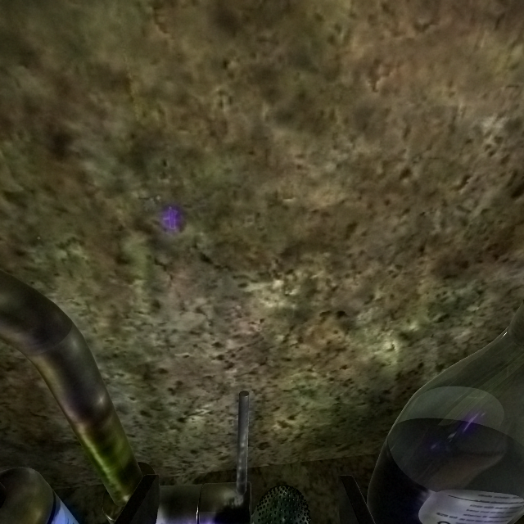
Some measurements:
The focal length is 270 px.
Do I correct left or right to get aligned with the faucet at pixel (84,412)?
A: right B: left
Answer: B: left
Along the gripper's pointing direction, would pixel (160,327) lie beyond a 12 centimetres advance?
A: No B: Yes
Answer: A: No
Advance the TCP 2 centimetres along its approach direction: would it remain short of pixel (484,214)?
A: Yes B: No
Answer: A: Yes
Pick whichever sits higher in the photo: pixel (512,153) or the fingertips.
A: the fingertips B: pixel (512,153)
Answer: B: pixel (512,153)
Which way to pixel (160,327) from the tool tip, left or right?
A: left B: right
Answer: A: left
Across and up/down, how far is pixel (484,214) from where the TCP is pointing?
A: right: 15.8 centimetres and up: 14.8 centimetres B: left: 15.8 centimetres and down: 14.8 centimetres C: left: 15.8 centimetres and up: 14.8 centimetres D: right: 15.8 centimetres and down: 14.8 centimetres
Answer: A: right: 15.8 centimetres and up: 14.8 centimetres
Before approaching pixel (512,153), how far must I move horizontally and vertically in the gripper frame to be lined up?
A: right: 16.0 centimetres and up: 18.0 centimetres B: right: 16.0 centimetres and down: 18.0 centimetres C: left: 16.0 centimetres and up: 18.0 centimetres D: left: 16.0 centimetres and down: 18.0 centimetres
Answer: A: right: 16.0 centimetres and up: 18.0 centimetres
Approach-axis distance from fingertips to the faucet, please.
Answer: 0.6 centimetres.
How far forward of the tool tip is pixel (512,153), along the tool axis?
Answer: 0.9 centimetres.
